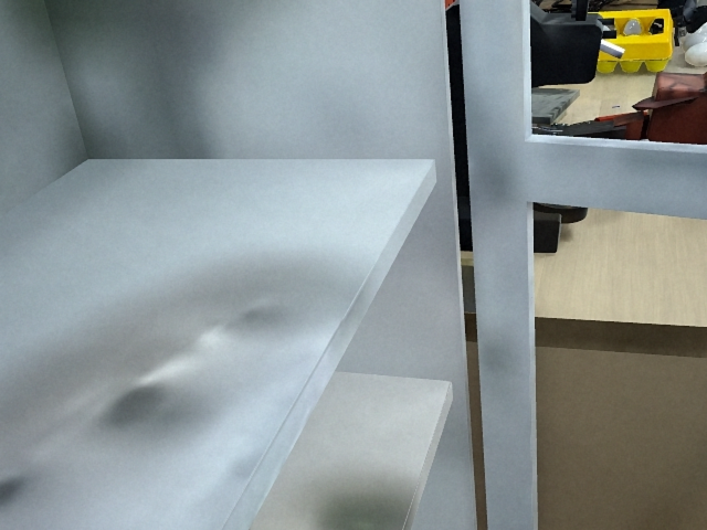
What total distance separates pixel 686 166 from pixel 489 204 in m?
0.186

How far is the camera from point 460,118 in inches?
40.63

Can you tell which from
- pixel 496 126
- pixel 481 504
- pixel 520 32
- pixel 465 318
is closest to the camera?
pixel 520 32

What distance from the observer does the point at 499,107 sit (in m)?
0.761

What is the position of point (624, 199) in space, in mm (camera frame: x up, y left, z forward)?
(59, -243, 744)

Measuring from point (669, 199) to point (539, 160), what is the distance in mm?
119

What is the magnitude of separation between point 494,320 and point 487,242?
92 millimetres

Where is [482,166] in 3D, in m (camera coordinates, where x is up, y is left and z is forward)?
(0.095, -0.124, 0.798)

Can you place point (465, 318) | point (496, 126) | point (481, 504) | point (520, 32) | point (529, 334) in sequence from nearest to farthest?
point (520, 32) < point (496, 126) < point (529, 334) < point (465, 318) < point (481, 504)

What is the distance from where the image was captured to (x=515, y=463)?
0.956 meters

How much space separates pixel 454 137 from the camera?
1046 millimetres

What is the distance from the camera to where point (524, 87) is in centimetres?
74.1

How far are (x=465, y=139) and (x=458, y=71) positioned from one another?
3.43 inches

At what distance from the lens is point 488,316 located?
877mm

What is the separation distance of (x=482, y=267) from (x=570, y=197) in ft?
0.416

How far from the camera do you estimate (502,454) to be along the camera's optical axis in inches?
37.78

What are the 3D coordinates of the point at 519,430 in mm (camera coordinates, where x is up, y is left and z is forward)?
(-185, -186, 930)

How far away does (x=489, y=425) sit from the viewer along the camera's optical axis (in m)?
0.948

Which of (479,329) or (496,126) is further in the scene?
(479,329)

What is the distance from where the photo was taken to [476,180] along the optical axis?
80.8cm

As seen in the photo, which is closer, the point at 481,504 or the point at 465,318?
the point at 465,318

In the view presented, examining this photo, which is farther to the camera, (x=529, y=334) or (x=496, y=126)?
(x=529, y=334)

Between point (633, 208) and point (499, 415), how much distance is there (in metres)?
0.304
